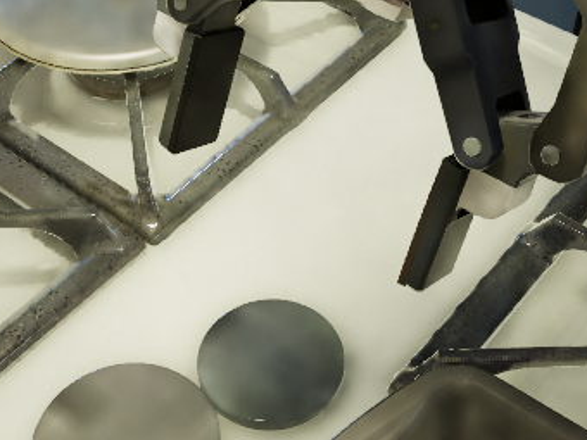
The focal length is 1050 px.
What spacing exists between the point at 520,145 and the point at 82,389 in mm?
276

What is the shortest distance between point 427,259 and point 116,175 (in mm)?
359

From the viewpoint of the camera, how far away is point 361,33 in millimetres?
630

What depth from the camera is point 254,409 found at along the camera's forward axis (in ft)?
1.490

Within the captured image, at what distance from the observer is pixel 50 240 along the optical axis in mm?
564

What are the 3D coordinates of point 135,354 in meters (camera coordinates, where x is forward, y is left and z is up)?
(0.481, 0.072, -0.061)

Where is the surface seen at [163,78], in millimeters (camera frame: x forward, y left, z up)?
(623, 78, 84)

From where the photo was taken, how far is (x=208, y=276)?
51.1cm

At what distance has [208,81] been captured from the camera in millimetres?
300

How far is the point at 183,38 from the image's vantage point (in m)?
0.290

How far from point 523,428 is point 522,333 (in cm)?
13.8

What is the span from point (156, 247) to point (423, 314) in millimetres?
136

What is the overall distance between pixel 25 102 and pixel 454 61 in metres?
0.444

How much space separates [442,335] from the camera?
0.477 metres

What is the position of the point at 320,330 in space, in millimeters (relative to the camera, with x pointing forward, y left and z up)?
(481, -12, -50)

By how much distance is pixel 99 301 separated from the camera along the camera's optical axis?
0.501 meters

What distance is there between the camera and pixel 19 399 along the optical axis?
0.466 metres
